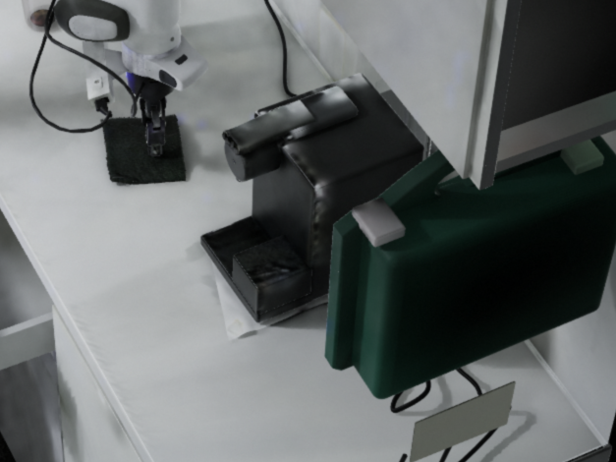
1. Does the camera see the surface at (208, 151) from a shorter distance than the surface at (442, 174)? Reply YES or NO.
NO.
2. For this photo, is the surface at (29, 221) or the surface at (553, 186) closer to the camera?
surface at (553, 186)
3. how far is the surface at (442, 174) from the surface at (142, 293) in real life
I need it in cm. A rough figure will do.
77
4. More than 670 centimetres between the camera and the surface at (64, 321)? Reply YES or NO.
NO.
5. What distance is the surface at (142, 293) from the camera at? I need it in cm. A rough figure will do.
291
6. Find the depth of the surface at (58, 230). I need it in cm. A rough figure will do.
299
